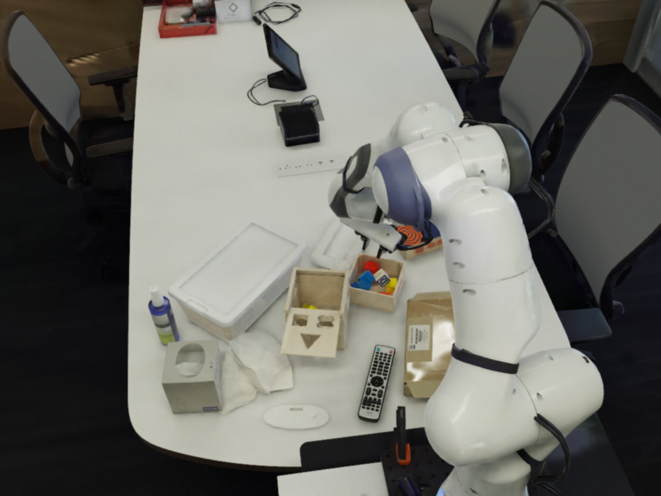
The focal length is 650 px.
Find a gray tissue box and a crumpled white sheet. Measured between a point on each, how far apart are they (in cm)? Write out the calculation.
Gray tissue box: at (193, 382), depth ≈ 139.9 cm
Crumpled white sheet: at (257, 372), depth ≈ 150.0 cm
Difference in the image plane ≈ 12.6 cm
Depth difference = 150.0 - 139.9 = 10.1 cm
Straight-line distance = √(difference in the image plane² + depth difference²) = √(12.6² + 10.1²) = 16.1 cm
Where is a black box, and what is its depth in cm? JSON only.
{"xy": [297, 121], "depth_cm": 220.1}
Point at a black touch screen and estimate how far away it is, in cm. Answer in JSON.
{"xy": [282, 77], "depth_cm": 249.9}
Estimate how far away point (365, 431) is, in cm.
145.0
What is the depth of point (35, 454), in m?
2.246
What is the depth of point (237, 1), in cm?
280.9
